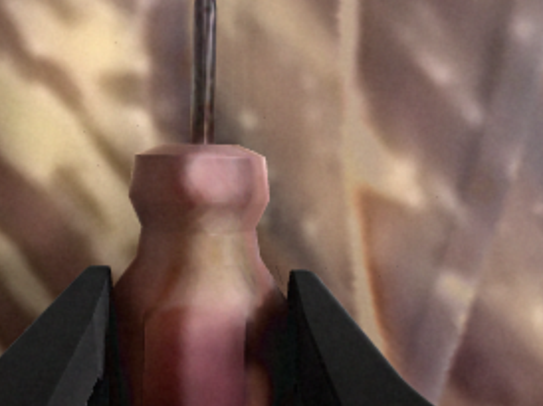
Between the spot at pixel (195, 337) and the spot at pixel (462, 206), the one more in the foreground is the spot at pixel (195, 337).
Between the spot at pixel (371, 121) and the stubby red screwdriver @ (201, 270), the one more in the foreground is the stubby red screwdriver @ (201, 270).
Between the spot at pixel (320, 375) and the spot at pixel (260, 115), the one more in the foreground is the spot at pixel (320, 375).
